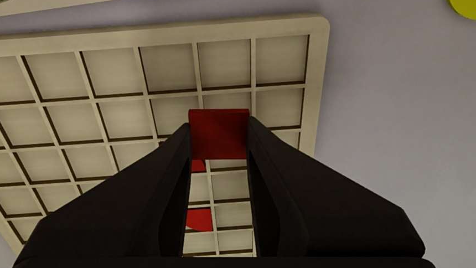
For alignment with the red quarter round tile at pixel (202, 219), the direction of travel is left.
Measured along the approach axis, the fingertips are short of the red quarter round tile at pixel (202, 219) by 32 mm.
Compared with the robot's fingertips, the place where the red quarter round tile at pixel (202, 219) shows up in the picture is lower.
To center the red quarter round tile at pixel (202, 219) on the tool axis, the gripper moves 11 mm to the left and 101 mm down.
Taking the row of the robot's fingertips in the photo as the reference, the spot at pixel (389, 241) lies below it.
